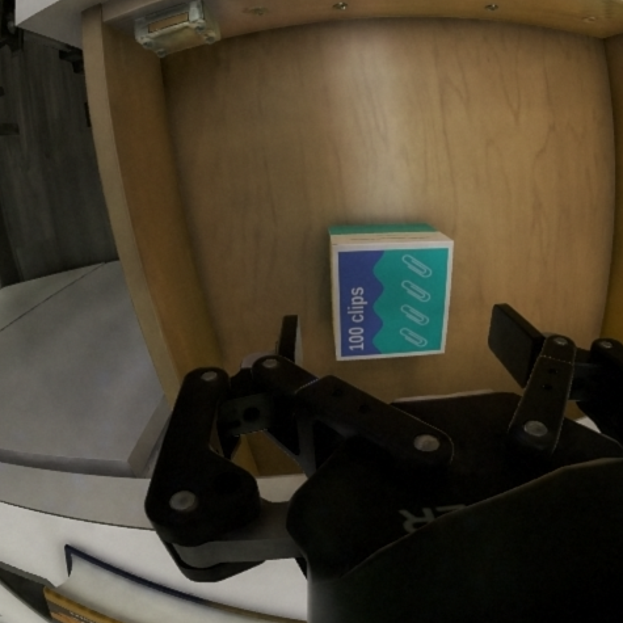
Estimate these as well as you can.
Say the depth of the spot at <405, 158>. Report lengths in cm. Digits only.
23.6
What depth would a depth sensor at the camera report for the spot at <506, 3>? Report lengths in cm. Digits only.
15.6
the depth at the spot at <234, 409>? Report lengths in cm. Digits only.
10.8
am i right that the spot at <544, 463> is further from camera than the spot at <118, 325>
Nope
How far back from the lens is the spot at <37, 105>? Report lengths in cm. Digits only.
79.9
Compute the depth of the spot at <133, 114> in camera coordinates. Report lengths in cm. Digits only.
17.3
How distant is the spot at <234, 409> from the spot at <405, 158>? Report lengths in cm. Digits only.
20.5
